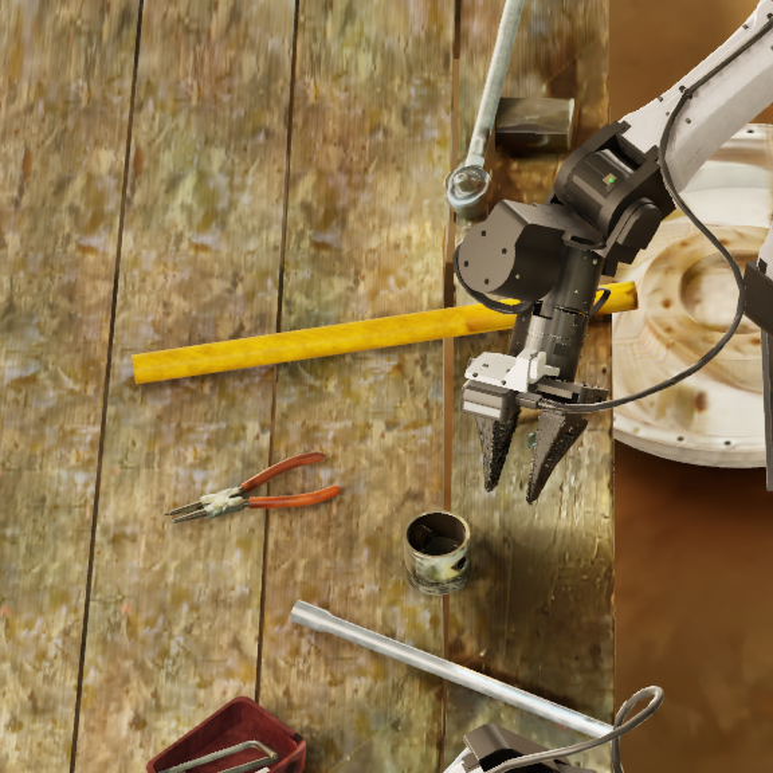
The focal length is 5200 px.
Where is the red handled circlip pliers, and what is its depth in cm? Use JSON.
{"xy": [223, 501], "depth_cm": 436.2}
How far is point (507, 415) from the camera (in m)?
4.04
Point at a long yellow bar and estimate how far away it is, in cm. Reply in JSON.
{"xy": [157, 372], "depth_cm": 446.1}
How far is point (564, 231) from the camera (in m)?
4.07
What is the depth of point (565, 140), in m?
4.67
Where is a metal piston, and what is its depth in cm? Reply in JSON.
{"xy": [428, 554], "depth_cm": 432.0}
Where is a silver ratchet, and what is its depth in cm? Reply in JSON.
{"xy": [465, 185], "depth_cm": 458.4}
